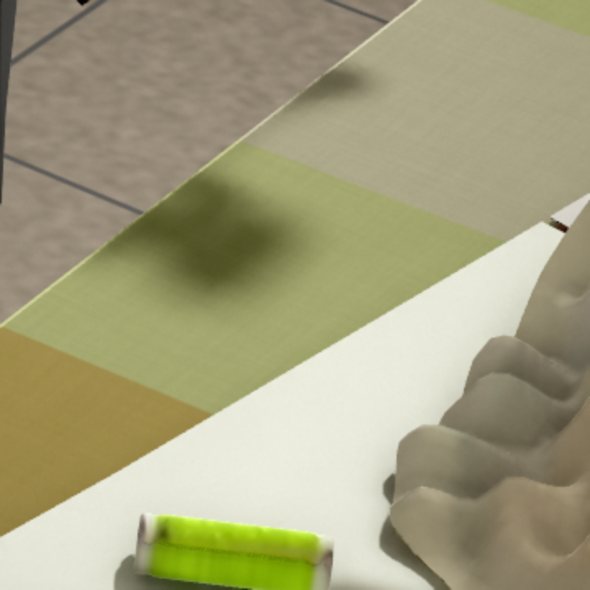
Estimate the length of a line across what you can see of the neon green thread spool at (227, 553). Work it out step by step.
True span ~ 6.5 cm
Edges: (136, 542), (332, 566)
Apparent span = sqrt((332 - 136)**2 + (566 - 542)**2) = 197 px
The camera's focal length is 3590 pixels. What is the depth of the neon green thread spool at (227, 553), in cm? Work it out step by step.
Distance from the camera = focal length * true span / apparent span = 3590 * 6.5 / 197 = 118.5 cm
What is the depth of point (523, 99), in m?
1.499
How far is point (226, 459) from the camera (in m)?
1.263
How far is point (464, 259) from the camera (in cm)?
139.0
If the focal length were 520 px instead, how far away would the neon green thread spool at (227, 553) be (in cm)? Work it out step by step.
Distance from the camera = focal length * true span / apparent span = 520 * 6.5 / 197 = 17.2 cm
